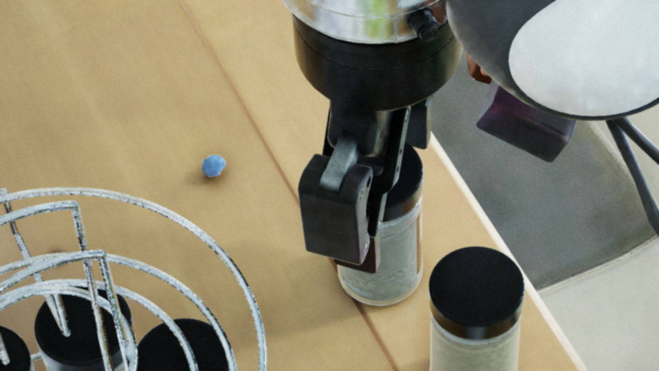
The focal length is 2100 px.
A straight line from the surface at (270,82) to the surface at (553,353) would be 22.9 centimeters long.
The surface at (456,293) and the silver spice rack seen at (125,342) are 18.6 centimeters apart.
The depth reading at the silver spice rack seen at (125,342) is 84.7 centimeters.
